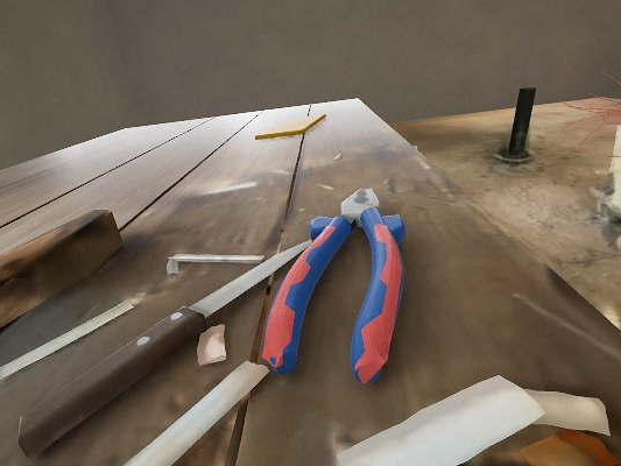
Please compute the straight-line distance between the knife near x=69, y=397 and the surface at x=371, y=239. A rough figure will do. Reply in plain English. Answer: The knife near x=69, y=397 and the surface at x=371, y=239 sit about 17 cm from each other.
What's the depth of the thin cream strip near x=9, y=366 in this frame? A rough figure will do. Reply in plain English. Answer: The thin cream strip near x=9, y=366 is at a depth of 17 cm.
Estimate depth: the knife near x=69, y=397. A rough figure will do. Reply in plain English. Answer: From where the picture was taken, the knife near x=69, y=397 is about 13 cm away.
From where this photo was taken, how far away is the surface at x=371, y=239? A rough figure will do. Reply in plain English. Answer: The surface at x=371, y=239 has a depth from the camera of 23 cm.
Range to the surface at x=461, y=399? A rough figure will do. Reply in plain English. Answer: The surface at x=461, y=399 appears at a camera distance of 13 cm.
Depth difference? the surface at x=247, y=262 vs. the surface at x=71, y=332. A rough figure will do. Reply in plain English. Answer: Behind the surface at x=71, y=332, at a greater camera distance, sits the surface at x=247, y=262, by 5 cm.
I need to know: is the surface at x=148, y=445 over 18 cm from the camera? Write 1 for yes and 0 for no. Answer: 0
